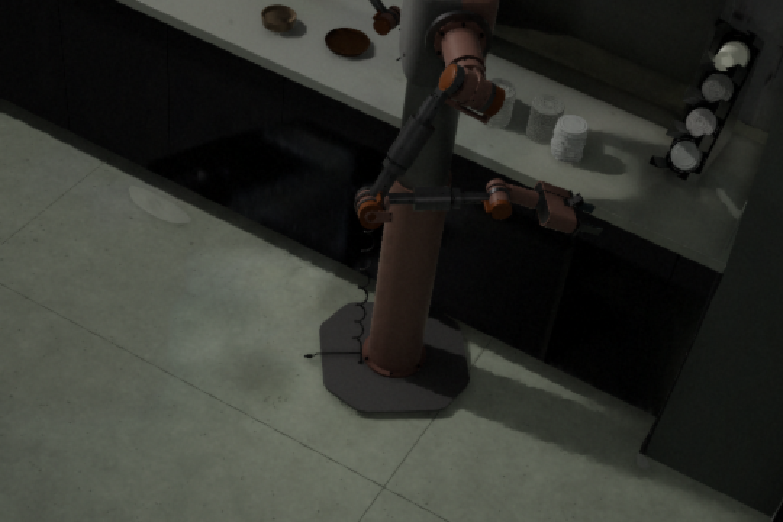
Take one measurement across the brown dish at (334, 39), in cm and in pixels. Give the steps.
Actual span ≈ 14.3 cm
Edge pixels: (324, 42), (369, 42)
Apparent span = 369 - 324 = 45 px
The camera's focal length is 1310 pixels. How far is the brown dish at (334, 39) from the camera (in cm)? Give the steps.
Distance = focal length × actual span / apparent span = 1310 × 14.3 / 45 = 416.3 cm
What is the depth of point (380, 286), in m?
4.036
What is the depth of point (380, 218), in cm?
310.3
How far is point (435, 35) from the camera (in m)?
3.196
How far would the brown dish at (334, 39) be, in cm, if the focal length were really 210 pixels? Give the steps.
Distance = focal length × actual span / apparent span = 210 × 14.3 / 45 = 66.7 cm
